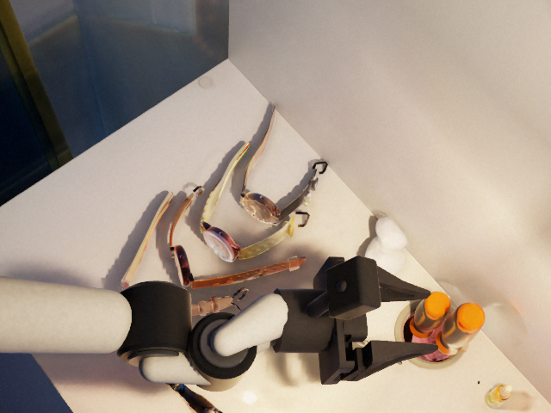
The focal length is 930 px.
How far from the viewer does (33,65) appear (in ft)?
4.67

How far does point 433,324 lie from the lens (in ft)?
3.02

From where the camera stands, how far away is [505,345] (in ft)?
3.05

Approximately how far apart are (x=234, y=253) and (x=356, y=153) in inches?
6.32

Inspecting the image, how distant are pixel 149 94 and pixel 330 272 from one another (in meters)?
0.86

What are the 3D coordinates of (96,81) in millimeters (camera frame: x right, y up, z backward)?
(-345, 242, -1798)

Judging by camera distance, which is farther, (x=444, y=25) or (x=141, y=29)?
(x=141, y=29)

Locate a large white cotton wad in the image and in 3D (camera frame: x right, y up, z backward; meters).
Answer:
(393, 258), at (0.120, -0.053, -0.954)

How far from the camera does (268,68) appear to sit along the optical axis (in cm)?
100.1

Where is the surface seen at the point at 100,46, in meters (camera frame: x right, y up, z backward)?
(-0.306, 0.280, -1.624)

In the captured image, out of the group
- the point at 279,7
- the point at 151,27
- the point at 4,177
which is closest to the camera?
the point at 279,7

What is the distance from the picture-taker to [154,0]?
125.9 cm

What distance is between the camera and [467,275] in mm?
906

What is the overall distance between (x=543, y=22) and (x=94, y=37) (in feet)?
3.77

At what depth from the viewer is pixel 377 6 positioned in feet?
2.45

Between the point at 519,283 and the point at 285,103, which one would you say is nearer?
the point at 519,283

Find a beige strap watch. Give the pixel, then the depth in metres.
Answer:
[160,212], 0.976 metres

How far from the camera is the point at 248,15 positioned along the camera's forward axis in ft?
3.16

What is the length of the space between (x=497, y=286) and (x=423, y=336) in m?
0.13
